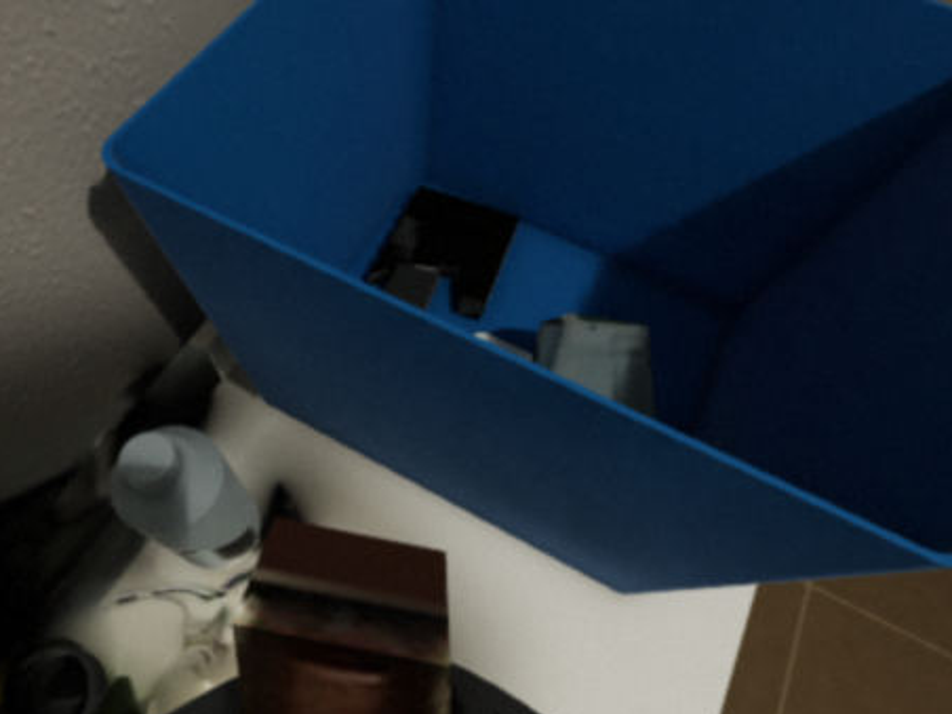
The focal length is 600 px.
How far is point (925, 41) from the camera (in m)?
0.331
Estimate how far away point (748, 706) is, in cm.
113.8
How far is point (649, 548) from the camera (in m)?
0.315
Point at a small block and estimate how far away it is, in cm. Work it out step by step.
Location: (346, 645)
Opposite edges: (233, 638), (448, 638)
Size in the image = 448 − 233 = 215 px
Physical size ≈ 2.9 cm
Distance from the camera = focal length × physical size ÷ size in the image = 600 × 2.9 ÷ 215 = 8.1 cm
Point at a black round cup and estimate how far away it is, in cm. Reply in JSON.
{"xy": [51, 681], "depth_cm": 39.6}
